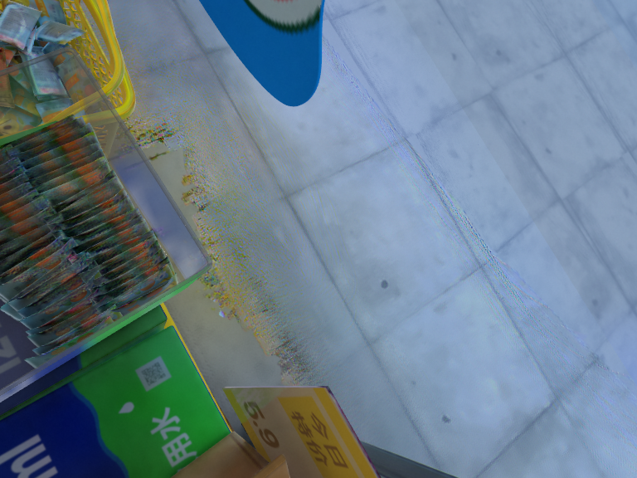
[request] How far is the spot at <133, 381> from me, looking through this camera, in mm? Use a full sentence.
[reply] The camera sees the spot at <133, 381> at a depth of 517 millimeters.
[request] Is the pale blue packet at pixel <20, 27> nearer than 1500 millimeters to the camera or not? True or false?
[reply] True.
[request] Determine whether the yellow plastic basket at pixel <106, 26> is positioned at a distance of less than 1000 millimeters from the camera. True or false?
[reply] True.
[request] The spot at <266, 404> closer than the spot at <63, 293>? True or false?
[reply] True.
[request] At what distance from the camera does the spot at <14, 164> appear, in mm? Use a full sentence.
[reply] As far as I can tell, the spot at <14, 164> is 485 millimeters from the camera.
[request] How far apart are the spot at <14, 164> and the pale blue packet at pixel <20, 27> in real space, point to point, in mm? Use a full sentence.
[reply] Going straight from the spot at <14, 164> to the pale blue packet at pixel <20, 27> covers 316 millimeters.
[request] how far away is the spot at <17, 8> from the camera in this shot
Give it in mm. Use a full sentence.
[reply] The spot at <17, 8> has a depth from the camera of 679 millimeters.
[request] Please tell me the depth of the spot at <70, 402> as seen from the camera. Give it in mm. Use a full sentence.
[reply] From where the picture was taken, the spot at <70, 402> is about 491 millimeters away.
